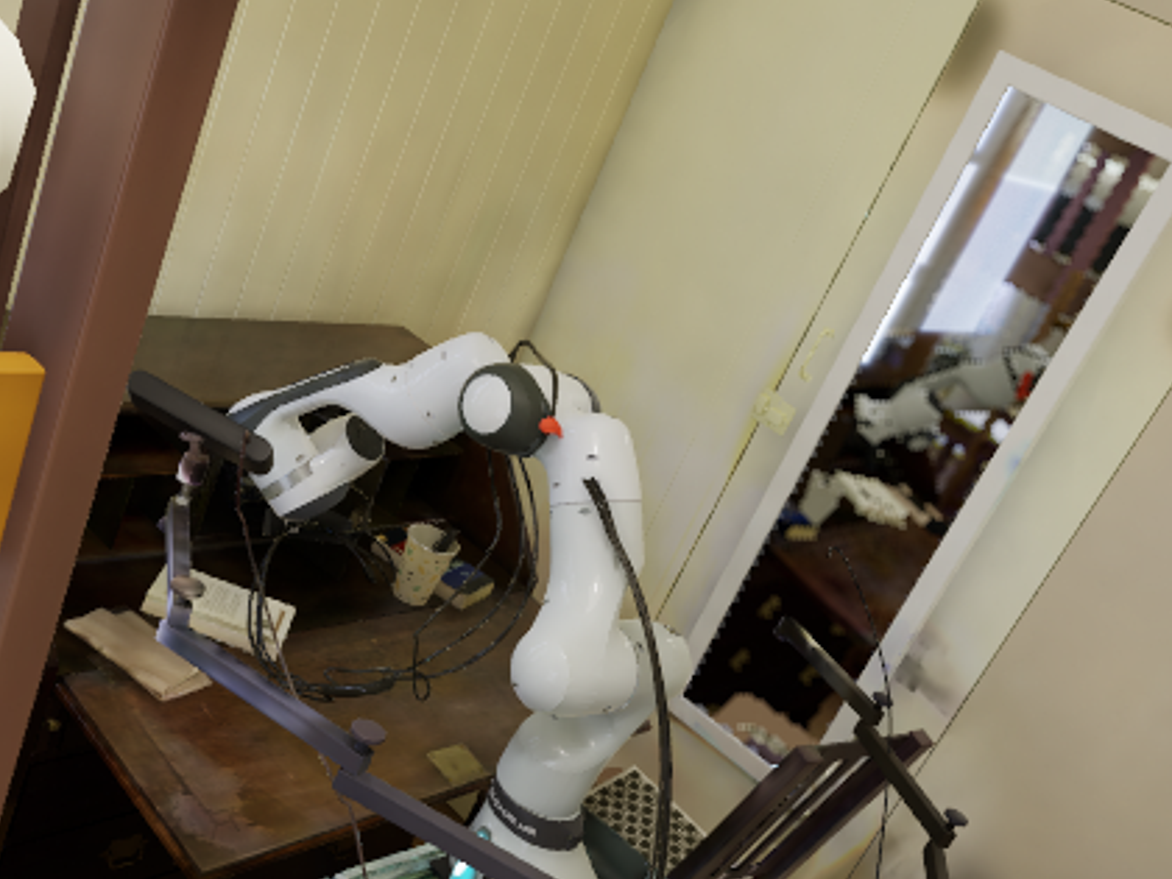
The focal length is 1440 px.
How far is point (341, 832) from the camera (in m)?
1.864
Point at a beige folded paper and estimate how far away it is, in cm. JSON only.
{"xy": [160, 676], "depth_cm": 187.4}
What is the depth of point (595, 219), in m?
2.914
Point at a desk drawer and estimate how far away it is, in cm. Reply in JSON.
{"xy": [32, 860], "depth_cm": 199.7}
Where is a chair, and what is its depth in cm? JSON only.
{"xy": [852, 791], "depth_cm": 239.6}
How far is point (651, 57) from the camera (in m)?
2.789
